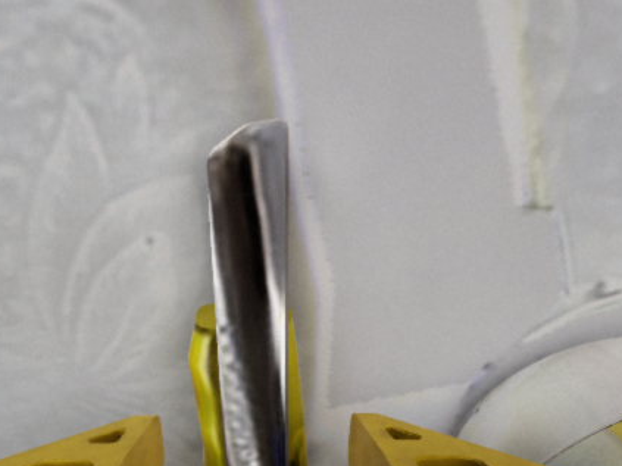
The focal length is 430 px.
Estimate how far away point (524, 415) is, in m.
0.096
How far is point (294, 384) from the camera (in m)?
0.093
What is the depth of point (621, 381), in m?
0.089
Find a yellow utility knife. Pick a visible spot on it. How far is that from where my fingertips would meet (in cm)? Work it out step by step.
Where the fingertips would meet: at (256, 435), depth ≈ 9.4 cm
Yellow utility knife: at (258, 394), depth ≈ 9.1 cm
Forward = object depth - fingertip depth = 9.1 - 9.4 = -0.3 cm
Right of the fingertips ≈ 0.0 cm
Down from the fingertips ≈ -1.0 cm
Straight-line distance = √(forward² + right² + down²) = √((-0.3)² + 0.0² + (-1.0)²) = 1.0 cm
